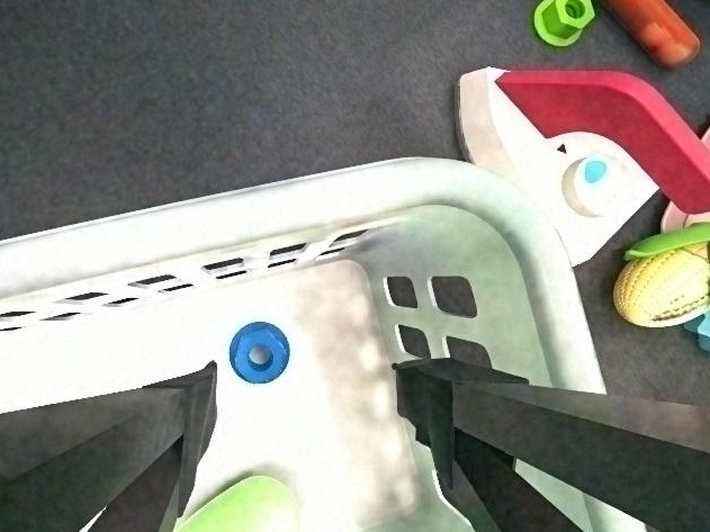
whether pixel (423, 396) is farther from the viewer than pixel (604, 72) no
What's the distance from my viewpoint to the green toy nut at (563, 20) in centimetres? 24 centimetres
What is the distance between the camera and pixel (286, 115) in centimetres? 21 centimetres
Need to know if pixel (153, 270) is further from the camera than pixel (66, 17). no
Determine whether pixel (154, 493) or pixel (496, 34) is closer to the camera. pixel (154, 493)
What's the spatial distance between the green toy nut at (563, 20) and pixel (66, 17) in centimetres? 30 centimetres
